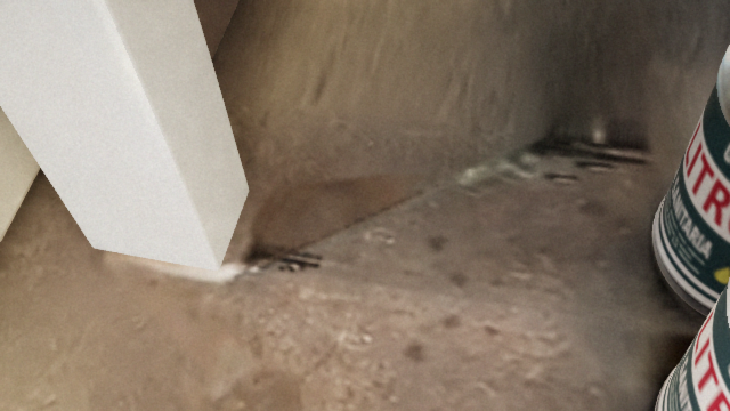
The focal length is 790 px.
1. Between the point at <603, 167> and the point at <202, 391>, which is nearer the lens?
The point at <202, 391> is in front.
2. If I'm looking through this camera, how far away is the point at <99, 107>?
525 mm or so.
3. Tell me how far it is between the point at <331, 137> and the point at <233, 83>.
Just about 130 mm.
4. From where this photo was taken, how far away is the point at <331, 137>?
The camera is 779 mm from the point at <331, 137>.
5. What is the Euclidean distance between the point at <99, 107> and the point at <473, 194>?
Roughly 350 mm in a straight line.
